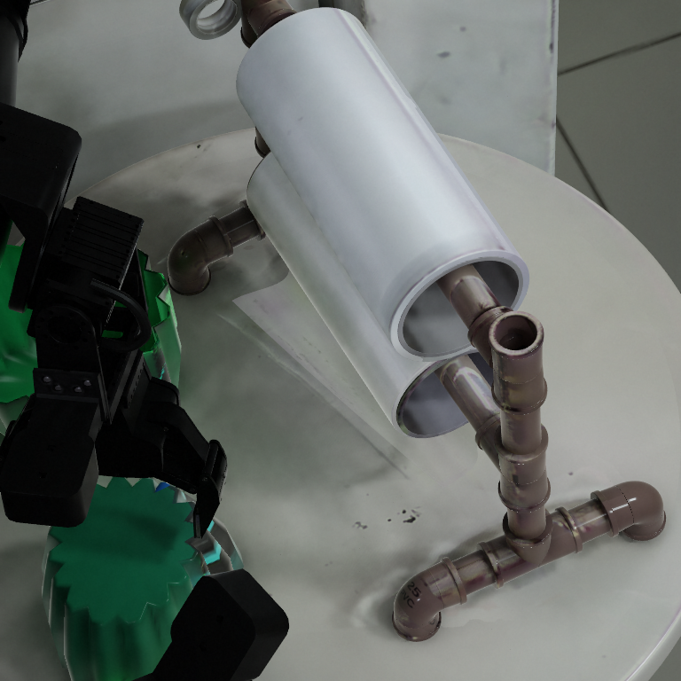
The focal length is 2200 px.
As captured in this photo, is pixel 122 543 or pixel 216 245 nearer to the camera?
pixel 122 543

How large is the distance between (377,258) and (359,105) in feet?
0.373

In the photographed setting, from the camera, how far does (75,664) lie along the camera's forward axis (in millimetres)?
1449

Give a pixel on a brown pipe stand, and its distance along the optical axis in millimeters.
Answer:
(485, 409), 1423 millimeters

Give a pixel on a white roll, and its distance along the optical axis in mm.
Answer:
[345, 99], 1423 mm

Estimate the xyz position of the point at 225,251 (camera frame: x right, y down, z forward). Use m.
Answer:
(-0.087, -0.068, 1.664)

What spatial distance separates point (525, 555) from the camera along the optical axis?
147.3 centimetres

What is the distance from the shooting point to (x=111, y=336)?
5.432ft

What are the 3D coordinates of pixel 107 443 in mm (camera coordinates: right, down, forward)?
(-142, 63, 1340)

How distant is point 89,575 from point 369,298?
0.259 metres

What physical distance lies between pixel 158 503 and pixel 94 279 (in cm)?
24.5

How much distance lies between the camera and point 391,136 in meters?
1.402

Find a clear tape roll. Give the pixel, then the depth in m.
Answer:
(211,31), 1.502 m

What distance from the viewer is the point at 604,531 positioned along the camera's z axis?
58.88 inches

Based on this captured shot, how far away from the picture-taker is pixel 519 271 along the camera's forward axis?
1.377m

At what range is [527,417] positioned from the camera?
1.345m

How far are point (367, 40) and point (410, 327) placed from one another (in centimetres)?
20.6

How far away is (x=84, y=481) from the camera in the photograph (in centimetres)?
123.7

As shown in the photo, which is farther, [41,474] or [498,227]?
[498,227]

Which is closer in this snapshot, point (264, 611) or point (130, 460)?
point (264, 611)
